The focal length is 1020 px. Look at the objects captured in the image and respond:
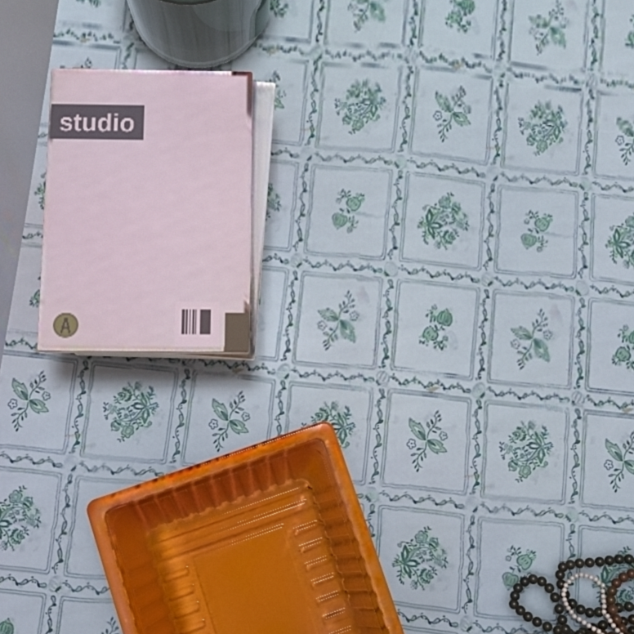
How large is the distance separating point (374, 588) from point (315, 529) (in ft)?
0.285

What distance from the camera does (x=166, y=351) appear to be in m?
0.803

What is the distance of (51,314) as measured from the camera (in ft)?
2.632

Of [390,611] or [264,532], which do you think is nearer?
[390,611]

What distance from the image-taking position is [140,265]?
0.812 m

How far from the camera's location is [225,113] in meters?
0.835

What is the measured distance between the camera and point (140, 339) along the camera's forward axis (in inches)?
31.60

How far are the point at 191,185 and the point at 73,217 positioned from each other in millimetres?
98

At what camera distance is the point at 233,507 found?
88.3 centimetres

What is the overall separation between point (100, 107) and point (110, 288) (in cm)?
15.2

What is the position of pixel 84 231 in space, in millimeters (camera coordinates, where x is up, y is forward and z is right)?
(68, 814, -186)

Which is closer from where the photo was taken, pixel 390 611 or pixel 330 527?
pixel 390 611

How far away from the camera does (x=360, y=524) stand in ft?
2.704

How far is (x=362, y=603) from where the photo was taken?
0.843m

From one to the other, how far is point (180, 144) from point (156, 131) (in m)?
0.023

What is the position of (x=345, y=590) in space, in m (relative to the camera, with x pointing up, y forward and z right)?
(-0.232, 0.875, 0.024)

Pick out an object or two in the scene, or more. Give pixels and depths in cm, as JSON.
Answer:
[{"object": "pink book", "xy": [113, 135], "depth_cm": 82.8}, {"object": "dark brown bead necklace", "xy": [564, 627], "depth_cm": 86.6}]

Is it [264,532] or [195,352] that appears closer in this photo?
[195,352]
